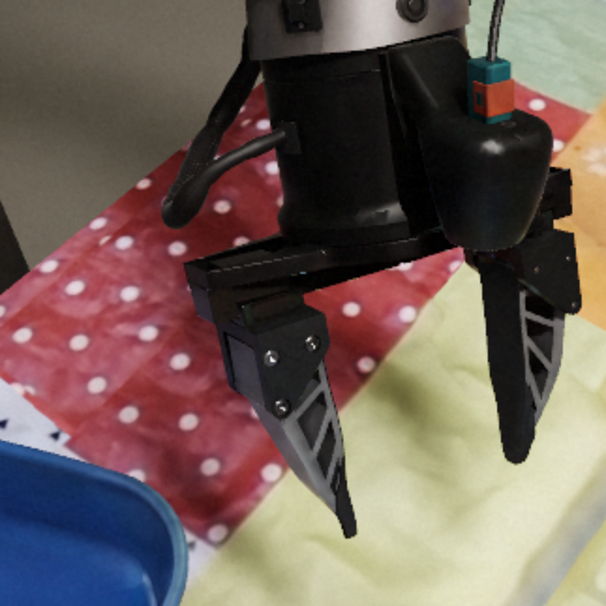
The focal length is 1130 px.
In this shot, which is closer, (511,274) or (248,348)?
(248,348)

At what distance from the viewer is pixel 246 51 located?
0.442m

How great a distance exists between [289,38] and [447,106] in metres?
0.055

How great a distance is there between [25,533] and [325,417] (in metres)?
0.231

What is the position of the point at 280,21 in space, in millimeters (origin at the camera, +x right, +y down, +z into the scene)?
(-7, -87, 351)

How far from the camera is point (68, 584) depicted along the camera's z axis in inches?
21.21

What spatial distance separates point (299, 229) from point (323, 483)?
0.089 metres

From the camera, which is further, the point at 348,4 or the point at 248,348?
the point at 248,348

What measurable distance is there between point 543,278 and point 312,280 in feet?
0.287

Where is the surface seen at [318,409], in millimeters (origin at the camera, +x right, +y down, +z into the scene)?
(5, 37, 391)

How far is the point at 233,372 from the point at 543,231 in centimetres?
12.6

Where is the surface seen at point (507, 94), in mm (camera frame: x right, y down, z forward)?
(58, -59, 318)

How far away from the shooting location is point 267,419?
1.287 ft

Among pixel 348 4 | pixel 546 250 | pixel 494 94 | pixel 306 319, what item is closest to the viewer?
pixel 494 94

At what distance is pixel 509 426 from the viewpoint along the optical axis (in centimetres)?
43.9

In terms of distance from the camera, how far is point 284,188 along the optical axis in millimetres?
385

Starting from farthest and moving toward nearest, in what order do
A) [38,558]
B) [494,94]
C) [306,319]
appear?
1. [38,558]
2. [306,319]
3. [494,94]

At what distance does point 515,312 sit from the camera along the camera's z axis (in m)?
0.417

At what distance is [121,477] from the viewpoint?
1.648 feet

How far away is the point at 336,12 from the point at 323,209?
6.4 cm

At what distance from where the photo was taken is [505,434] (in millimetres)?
443

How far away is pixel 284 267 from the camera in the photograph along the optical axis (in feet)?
1.195

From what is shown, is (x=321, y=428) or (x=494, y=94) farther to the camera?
(x=321, y=428)
